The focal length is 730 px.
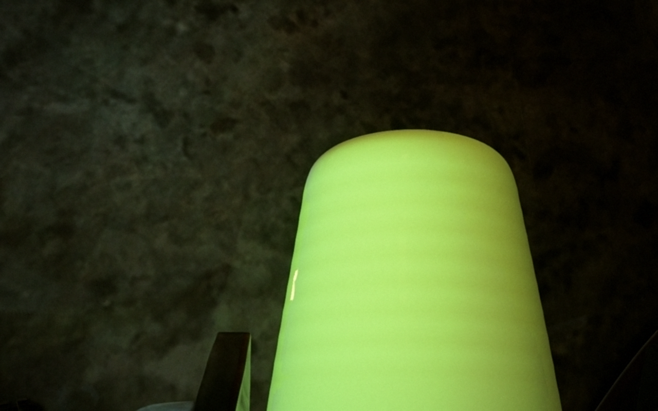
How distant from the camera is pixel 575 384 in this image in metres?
0.25

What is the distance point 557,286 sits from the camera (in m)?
0.26

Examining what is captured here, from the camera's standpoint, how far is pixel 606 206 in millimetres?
273

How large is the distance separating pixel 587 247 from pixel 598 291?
0.02m

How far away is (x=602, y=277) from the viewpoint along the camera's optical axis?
0.872ft

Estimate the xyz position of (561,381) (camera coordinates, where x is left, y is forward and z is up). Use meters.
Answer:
(-0.080, 0.250, -0.061)

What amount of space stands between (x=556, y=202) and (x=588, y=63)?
6.0 centimetres

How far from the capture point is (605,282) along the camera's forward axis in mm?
266

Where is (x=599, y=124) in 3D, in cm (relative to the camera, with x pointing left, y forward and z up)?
(-10.4, 27.9, 3.1)

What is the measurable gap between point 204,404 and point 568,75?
0.21m

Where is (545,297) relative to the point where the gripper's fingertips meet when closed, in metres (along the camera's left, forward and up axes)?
(-0.051, 0.083, 0.003)

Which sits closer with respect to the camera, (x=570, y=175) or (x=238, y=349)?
(x=238, y=349)

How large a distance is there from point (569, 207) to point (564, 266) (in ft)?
0.07

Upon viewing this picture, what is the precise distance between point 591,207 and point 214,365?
18.0 centimetres

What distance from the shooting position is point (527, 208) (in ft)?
0.84

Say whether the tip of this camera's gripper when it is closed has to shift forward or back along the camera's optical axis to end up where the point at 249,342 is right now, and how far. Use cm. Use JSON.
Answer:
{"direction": "back", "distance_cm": 2.2}

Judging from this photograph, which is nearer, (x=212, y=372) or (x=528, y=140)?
(x=212, y=372)

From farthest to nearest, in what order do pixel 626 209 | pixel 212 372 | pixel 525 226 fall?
pixel 626 209 > pixel 525 226 > pixel 212 372

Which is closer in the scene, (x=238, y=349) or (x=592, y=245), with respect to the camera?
(x=238, y=349)

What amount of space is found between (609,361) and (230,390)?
178 mm

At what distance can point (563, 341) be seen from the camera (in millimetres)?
254

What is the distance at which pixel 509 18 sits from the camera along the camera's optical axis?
270mm

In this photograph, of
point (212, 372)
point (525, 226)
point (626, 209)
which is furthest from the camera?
point (626, 209)

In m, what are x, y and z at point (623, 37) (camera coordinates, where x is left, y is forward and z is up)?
(-0.118, 0.292, 0.068)

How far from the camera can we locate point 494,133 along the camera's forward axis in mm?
258

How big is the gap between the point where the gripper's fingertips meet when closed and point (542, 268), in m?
0.10

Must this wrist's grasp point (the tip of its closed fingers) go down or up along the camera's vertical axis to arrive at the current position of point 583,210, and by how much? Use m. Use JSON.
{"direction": "up", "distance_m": 0.033}
